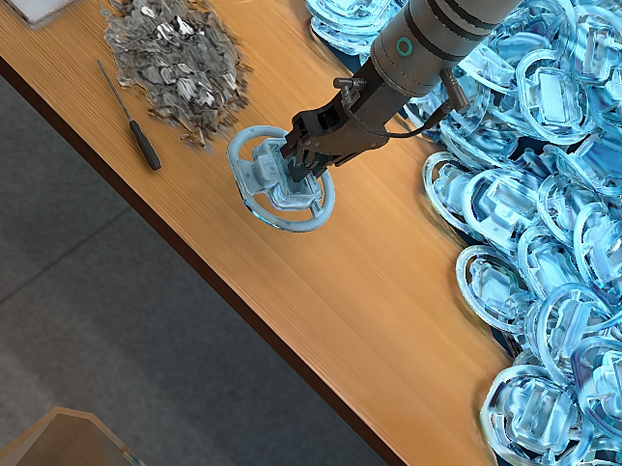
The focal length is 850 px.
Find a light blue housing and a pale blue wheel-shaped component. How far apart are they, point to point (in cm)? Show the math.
Light blue housing: pixel (488, 299), depth ~ 85.8 cm
Pale blue wheel-shaped component: pixel (276, 178), depth ~ 70.3 cm
Offset across the image ~ 23.6 cm
Depth offset = 85.8 - 70.3 = 15.5 cm
Straight-line distance = sqrt(offset across the image**2 + depth offset**2) = sqrt(23.6**2 + 15.5**2) = 28.2 cm
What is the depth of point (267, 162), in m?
0.708
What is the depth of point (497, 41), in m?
0.964
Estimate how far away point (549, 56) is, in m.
0.911
